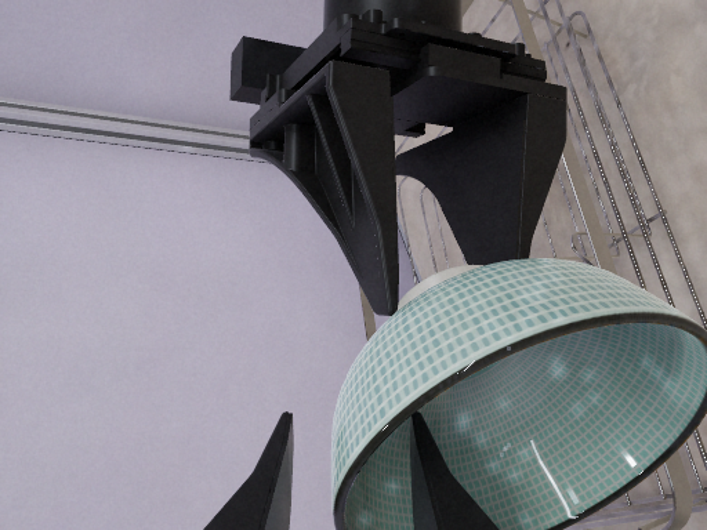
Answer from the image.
[request] How much more remote from the camera is the metal wire dish rack at pixel 594,221 than point 503,278?
[reply] 211mm
[request] How much more remote from the camera is point 485,148 than point 604,481?
[reply] 35mm
[request] How much more remote from the camera is point 111,69 than point 684,100?
[reply] 359mm
[request] Which is at less depth: point 575,443 or point 2,206?
[reply] point 575,443
[request] Any idea how far the metal wire dish rack at pixel 594,221 is from point 604,481?
[reply] 193mm
